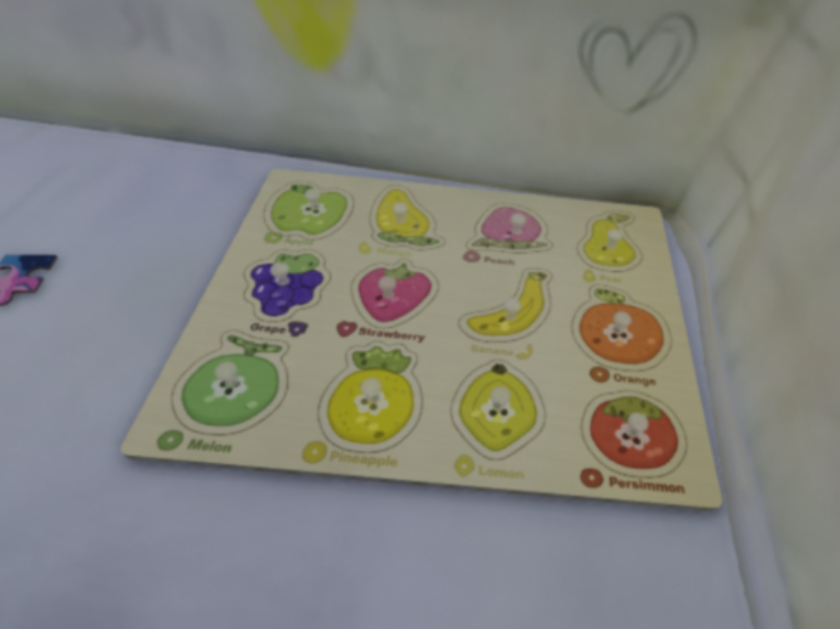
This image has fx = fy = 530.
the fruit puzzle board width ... 30.2 cm
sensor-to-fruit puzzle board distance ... 31.2 cm
